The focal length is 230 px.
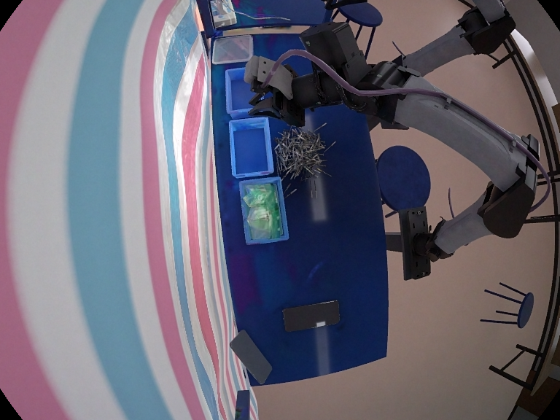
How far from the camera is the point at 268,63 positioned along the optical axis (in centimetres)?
30.0

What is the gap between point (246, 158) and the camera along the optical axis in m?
0.572

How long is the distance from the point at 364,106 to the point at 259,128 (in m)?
0.367

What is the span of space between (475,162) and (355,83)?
7.62 inches

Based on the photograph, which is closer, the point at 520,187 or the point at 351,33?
the point at 520,187

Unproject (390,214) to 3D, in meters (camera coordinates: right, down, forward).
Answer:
(0.673, 0.024, 1.284)

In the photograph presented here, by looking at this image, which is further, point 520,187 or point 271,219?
point 271,219

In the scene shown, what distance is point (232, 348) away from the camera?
1.546ft

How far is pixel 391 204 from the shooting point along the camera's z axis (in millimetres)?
899

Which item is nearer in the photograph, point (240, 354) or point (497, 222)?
point (497, 222)

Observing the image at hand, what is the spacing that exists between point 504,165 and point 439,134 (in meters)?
0.093

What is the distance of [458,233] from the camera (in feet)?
1.123

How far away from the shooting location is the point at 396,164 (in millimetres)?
917

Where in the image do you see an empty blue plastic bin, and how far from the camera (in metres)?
[254, 141], 0.577 metres

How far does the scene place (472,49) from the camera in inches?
10.85

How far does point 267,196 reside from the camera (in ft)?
1.725

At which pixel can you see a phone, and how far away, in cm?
[291, 316], 54.5 cm

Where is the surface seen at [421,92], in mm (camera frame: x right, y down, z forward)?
(168, -140, 210)

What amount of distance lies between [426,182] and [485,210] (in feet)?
2.644

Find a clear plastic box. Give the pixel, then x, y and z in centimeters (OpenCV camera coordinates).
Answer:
[243, 48], at (-11.8, -52.0, 60.3)
